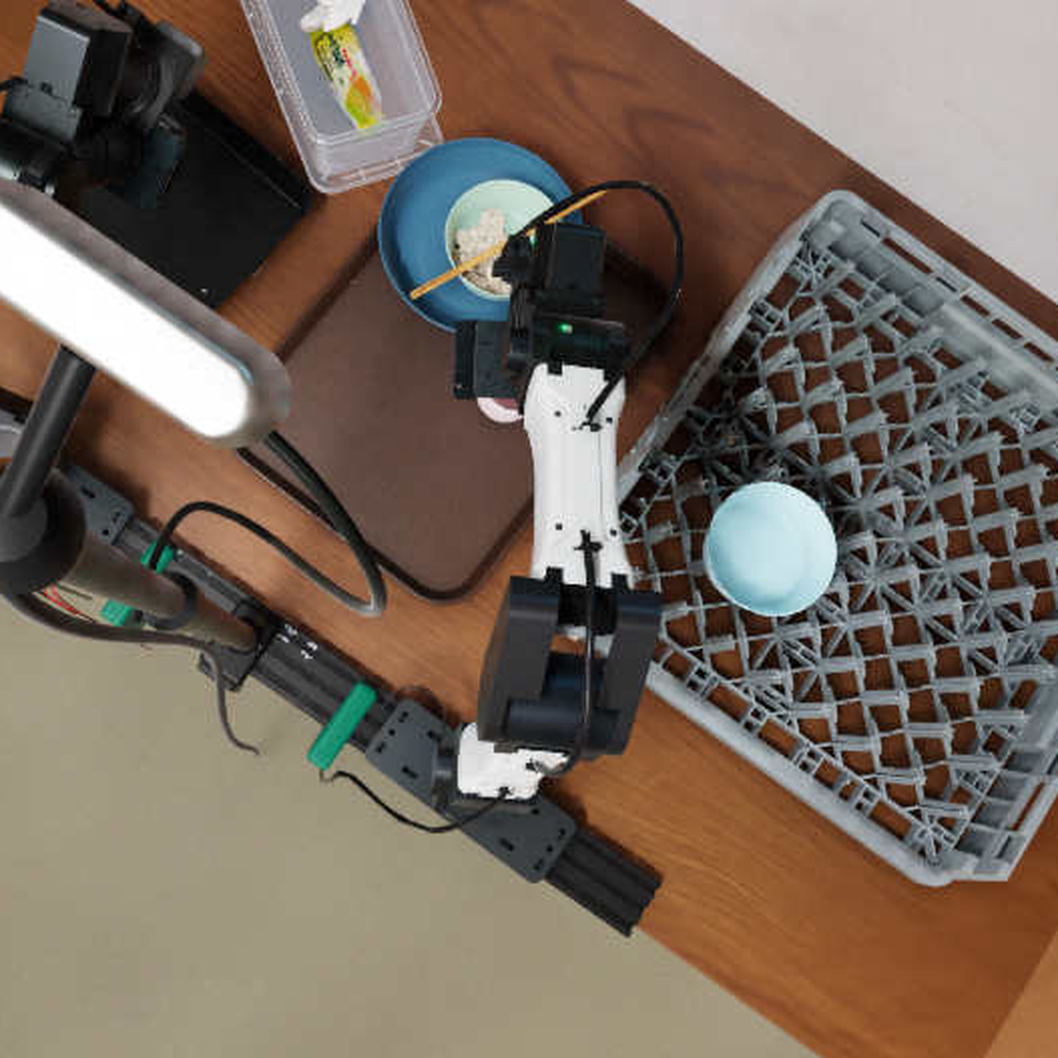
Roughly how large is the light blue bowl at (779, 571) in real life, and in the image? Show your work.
Actual span ≈ 11.6 cm
Opposite edges: (712, 519), (831, 578)
Span in the image = √((831 - 712)² + (578 - 519)²) = 133 px
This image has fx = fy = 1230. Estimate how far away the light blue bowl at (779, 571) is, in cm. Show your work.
Depth = focal length · actual span / span in the image = 1230 · 11.6 / 133 = 107.3 cm
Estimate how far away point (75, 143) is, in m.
0.848
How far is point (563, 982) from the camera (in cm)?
189.0
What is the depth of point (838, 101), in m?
1.244
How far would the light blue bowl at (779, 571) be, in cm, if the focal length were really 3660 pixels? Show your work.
Depth = focal length · actual span / span in the image = 3660 · 11.6 / 133 = 319.2 cm
